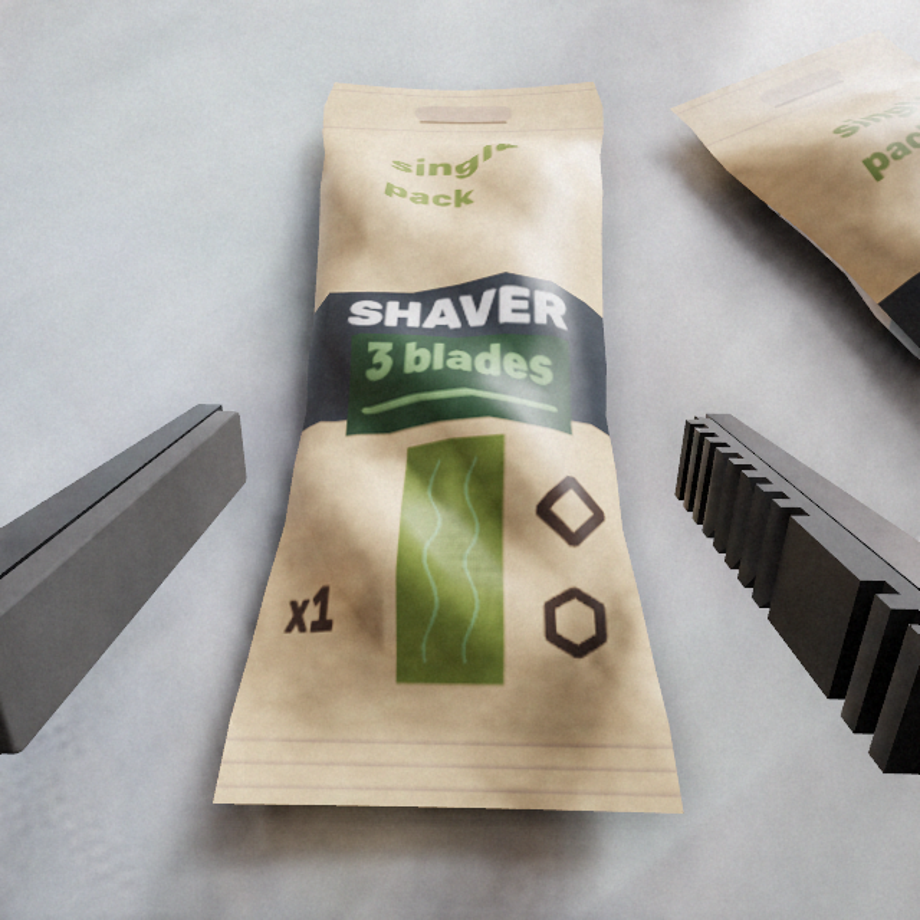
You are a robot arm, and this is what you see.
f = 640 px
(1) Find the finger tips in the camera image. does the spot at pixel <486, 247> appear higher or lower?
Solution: Higher.
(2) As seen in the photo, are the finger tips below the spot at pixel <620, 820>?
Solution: No.
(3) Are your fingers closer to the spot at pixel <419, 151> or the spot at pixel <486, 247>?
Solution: The spot at pixel <486, 247>.
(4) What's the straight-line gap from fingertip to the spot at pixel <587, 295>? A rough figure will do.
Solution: 5 cm.
